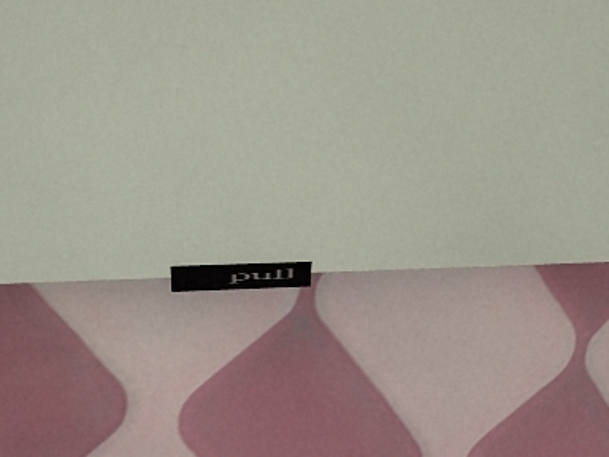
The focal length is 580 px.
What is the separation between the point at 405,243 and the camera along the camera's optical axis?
14.8cm

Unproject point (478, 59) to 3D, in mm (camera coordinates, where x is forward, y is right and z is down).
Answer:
(147, 42, -40)

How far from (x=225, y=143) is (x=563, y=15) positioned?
8.9cm

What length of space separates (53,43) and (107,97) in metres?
0.01

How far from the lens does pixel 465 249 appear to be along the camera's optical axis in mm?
152

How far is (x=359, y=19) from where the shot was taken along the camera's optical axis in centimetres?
14.0

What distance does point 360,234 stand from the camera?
0.14m

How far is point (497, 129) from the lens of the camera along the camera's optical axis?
0.493ft

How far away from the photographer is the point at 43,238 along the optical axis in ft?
0.43

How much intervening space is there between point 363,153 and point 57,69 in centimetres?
7.1

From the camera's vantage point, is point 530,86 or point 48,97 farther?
point 530,86

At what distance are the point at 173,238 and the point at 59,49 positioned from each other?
0.05 m

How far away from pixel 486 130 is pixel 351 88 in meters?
0.04

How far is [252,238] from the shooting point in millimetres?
140

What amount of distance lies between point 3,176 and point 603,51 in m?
0.15

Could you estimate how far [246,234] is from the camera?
139 millimetres

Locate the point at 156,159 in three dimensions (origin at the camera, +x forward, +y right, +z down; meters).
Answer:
(0.134, -0.034, -0.015)

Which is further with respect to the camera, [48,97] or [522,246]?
[522,246]

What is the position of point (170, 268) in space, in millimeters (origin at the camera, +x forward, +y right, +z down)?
(136, -32, 10)

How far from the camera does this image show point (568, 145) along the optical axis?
0.15 metres
